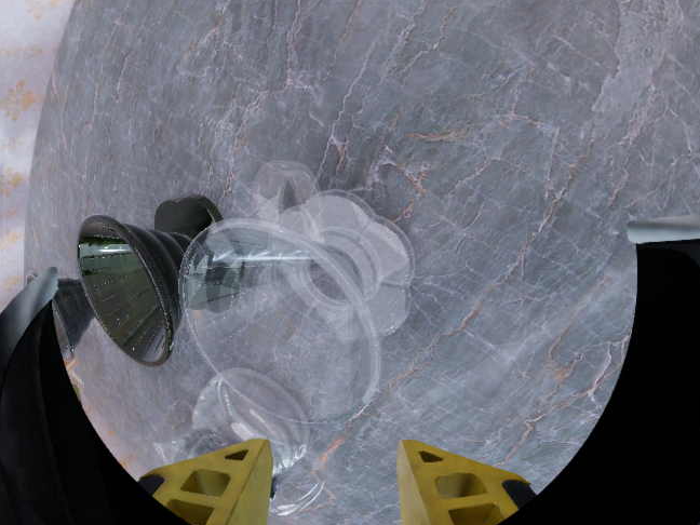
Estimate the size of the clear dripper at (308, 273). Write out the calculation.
Physical size ≈ 12.5 cm
Endpoints: (237, 397), (354, 194)
Size in the image = √((354 − 237)² + (397 − 194)²) = 234 px
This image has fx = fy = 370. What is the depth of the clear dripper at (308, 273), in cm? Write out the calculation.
Depth = focal length × physical size ÷ size in the image = 370 × 12.5 ÷ 234 = 19.8 cm
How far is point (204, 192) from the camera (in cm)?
25.3
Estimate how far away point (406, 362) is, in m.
0.231
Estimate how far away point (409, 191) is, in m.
0.193
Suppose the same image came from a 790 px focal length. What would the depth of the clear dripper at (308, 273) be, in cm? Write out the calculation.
Depth = focal length × physical size ÷ size in the image = 790 × 12.5 ÷ 234 = 42.2 cm
